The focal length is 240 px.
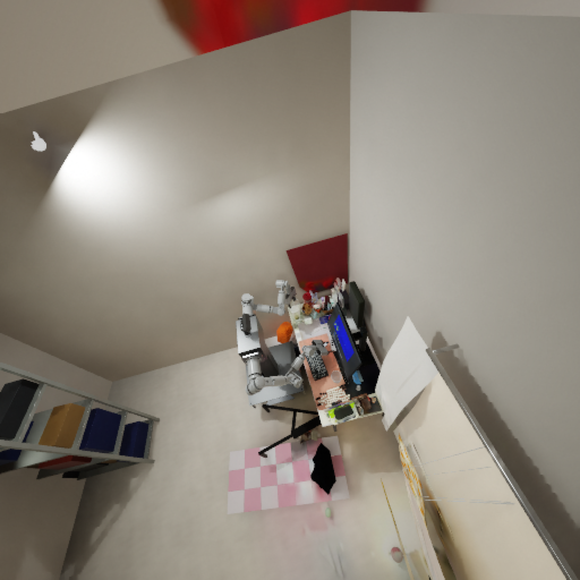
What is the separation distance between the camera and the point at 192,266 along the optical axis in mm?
2070

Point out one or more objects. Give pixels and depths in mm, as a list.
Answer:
- dark rectangular slab [359,307]: 2118 mm
- black monitor [340,339]: 2098 mm
- pink mat [331,361]: 2269 mm

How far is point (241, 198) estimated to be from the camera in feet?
5.617

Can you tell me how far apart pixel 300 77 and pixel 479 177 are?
1.092 metres

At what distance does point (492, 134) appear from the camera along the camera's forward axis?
64.0cm

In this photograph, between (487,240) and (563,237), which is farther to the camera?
(487,240)

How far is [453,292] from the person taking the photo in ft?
3.192

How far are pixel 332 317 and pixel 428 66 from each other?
1747mm

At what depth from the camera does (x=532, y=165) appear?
0.566 meters

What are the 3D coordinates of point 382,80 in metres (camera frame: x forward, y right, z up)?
(1.050, 0.397, 0.898)

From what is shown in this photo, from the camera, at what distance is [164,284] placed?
7.084ft

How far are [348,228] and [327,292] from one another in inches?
33.29

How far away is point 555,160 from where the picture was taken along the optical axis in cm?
52.0

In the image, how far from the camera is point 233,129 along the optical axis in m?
1.396

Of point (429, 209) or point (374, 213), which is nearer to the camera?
point (429, 209)

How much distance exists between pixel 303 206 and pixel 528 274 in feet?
4.747

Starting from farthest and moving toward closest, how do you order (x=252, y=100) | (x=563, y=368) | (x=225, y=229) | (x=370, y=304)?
(x=370, y=304) → (x=225, y=229) → (x=252, y=100) → (x=563, y=368)

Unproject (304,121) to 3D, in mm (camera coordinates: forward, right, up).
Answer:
(1437, 83, 989)
